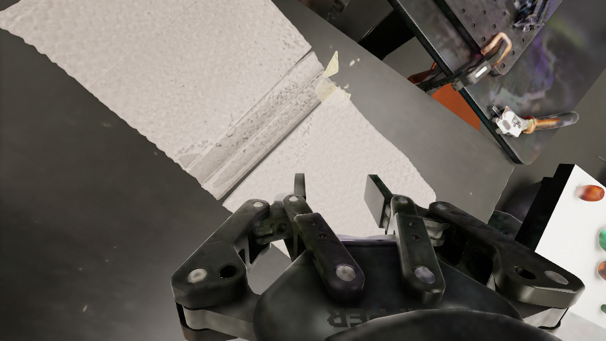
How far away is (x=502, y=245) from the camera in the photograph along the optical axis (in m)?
0.094

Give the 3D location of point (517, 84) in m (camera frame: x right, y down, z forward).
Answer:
(0.338, -0.135, 0.365)

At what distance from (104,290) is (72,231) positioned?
0.253ft

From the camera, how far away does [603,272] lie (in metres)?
0.594

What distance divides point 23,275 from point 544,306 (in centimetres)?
42.4

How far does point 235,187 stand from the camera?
0.962ft

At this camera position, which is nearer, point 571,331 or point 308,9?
point 308,9

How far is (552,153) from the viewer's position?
144.4cm

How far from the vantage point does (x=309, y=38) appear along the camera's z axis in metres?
0.298

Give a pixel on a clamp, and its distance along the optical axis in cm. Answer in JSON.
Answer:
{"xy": [502, 45], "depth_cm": 31.1}

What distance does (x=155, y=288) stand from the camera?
0.924ft

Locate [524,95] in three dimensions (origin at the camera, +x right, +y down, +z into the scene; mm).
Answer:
(353, -119, 370)

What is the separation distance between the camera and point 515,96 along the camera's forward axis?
0.366m

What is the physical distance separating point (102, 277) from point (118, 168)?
128mm

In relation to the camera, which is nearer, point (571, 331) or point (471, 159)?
point (471, 159)

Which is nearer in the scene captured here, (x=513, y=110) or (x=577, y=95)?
(x=513, y=110)

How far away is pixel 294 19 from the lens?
29.1cm

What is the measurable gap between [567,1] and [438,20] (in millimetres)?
250
